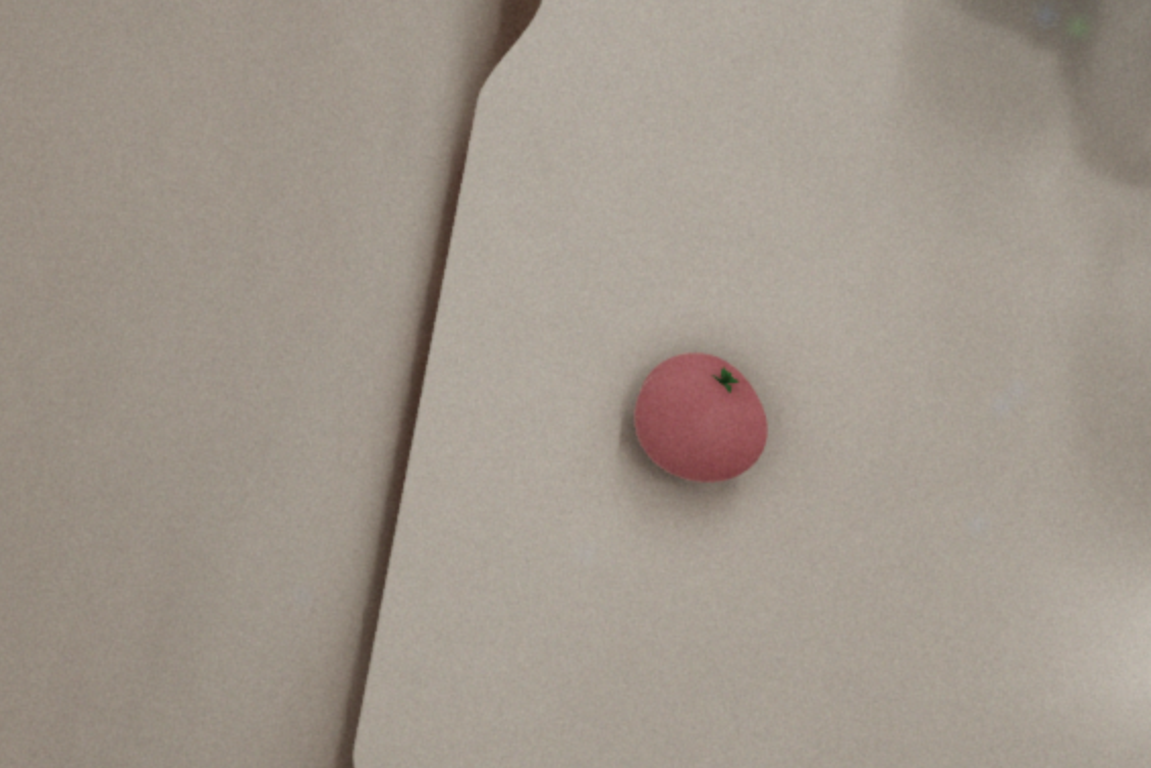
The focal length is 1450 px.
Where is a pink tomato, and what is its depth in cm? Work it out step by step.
Location: (703, 410)
Edges: (651, 370), (748, 468)
Apparent size = sqrt((748 - 651)**2 + (468 - 370)**2) = 138 px
Physical size ~ 7.1 cm
Distance = focal length * physical size / apparent size = 1450 * 7.1 / 138 = 74.6 cm
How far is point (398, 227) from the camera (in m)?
0.724
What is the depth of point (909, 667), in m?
0.733
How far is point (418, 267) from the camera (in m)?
0.786
